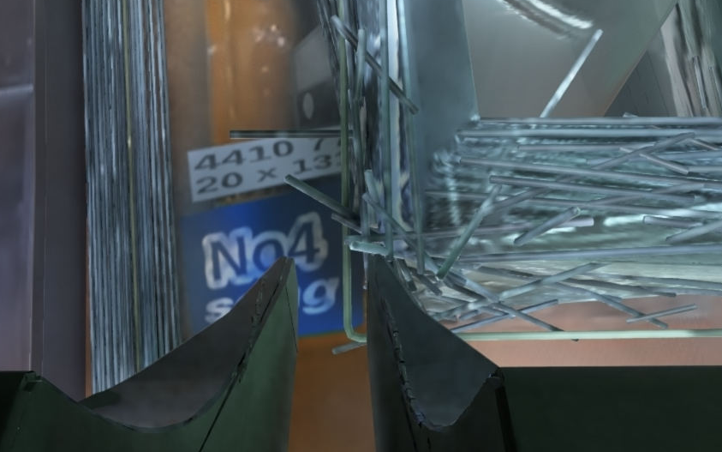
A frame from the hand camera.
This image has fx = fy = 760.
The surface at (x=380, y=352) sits 10.9 centimetres from the camera.
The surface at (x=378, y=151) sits 17.6 centimetres from the camera.
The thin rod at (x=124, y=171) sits 39.5 centimetres from the camera.
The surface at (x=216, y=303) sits 38.2 centimetres from the camera.
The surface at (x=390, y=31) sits 17.8 centimetres from the camera.
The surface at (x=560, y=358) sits 35.9 centimetres from the camera.
